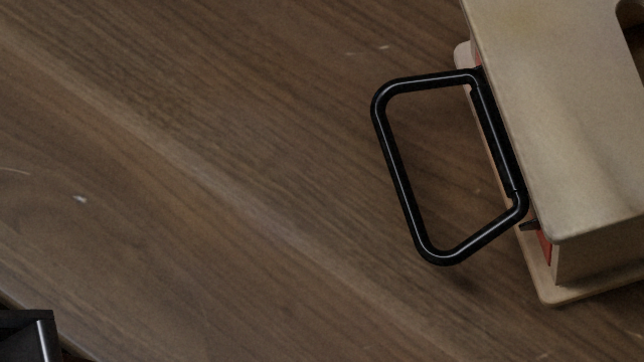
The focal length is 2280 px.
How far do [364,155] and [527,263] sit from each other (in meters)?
0.104

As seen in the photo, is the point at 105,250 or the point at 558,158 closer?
the point at 558,158

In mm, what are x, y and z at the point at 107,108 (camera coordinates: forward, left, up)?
(1205, 113, 39)

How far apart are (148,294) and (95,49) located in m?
0.140

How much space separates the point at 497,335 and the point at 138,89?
231 mm

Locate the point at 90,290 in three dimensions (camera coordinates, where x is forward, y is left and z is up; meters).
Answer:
(1.172, 0.119, -0.056)

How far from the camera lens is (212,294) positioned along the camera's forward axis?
116.7cm

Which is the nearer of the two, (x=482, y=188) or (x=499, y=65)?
(x=499, y=65)

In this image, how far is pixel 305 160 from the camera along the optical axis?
1188mm

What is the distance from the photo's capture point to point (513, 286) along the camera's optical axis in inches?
45.58

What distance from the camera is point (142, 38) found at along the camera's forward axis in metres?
1.216

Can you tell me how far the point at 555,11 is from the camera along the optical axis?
42.73 inches

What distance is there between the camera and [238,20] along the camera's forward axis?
3.990 ft

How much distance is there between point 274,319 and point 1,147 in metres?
0.174

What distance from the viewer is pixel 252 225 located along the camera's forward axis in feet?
3.864

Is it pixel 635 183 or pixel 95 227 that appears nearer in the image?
pixel 635 183

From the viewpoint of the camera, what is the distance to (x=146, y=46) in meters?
1.215
